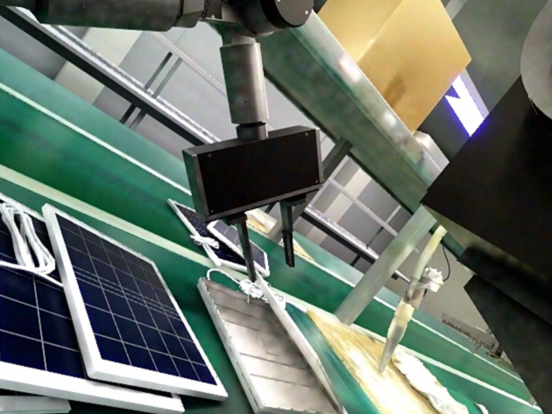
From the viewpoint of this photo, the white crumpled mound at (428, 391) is 0.830 m away.
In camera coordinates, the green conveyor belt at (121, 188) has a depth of 0.717 m.
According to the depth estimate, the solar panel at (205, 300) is 0.523 m from the camera.
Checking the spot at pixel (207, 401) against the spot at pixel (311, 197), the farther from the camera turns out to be the spot at pixel (311, 197).
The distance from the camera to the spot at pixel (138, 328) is 0.338 m.
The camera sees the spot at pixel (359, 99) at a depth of 0.667 m.
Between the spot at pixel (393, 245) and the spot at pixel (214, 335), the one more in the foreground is the spot at pixel (214, 335).
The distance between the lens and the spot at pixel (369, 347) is 0.884 m.
